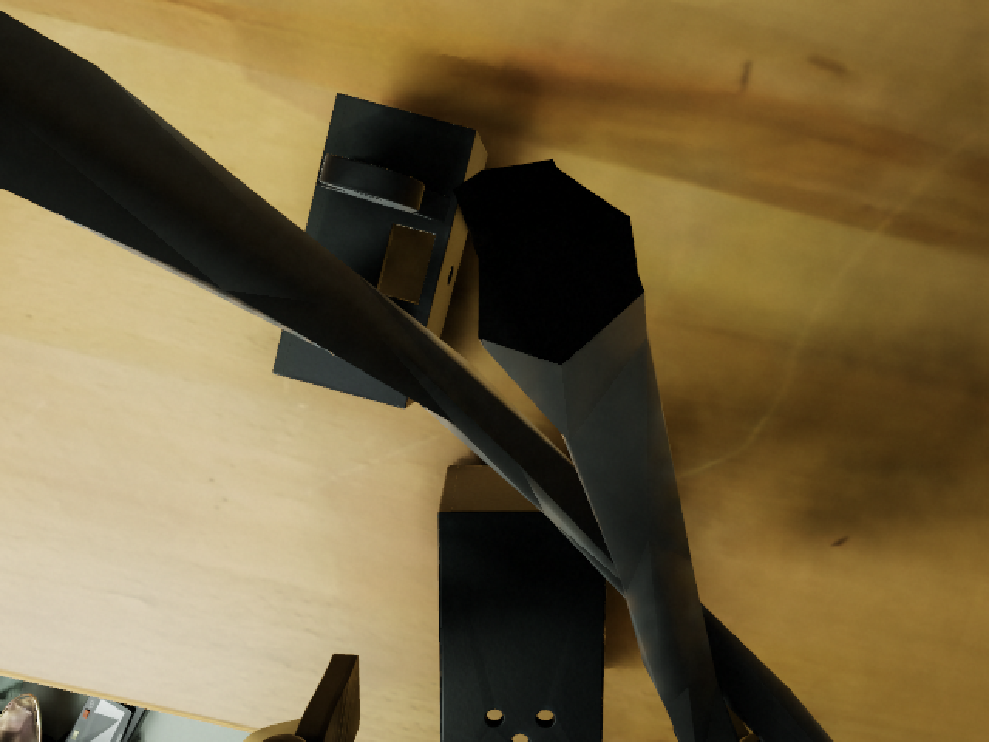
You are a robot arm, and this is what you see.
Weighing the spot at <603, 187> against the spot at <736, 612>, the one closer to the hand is the spot at <736, 612>.
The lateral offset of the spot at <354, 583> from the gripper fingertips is 0.052 m left.
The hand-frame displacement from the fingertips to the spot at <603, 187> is 0.027 m right, 0.136 m up and 0.029 m forward.
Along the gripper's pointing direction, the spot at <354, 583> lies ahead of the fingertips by 0.032 m.
